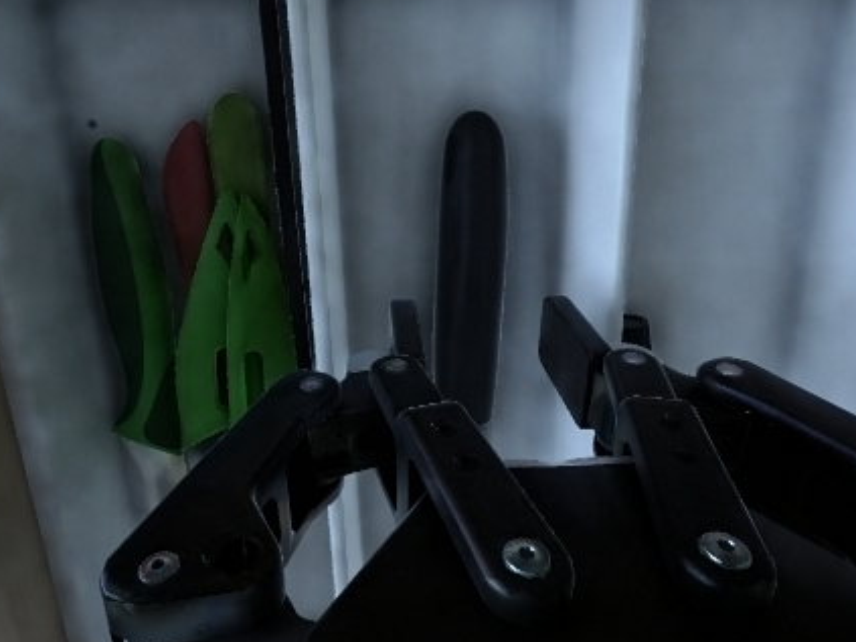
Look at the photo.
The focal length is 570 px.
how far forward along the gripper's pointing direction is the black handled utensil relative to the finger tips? 0.9 inches
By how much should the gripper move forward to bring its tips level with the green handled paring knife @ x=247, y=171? 1.7 inches
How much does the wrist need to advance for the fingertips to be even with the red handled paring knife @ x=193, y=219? 1.6 inches
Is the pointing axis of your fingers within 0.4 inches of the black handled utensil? no
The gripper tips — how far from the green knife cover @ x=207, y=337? 3.9 inches
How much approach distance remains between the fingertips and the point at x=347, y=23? 2.0 inches
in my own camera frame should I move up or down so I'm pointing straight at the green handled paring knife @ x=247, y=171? up
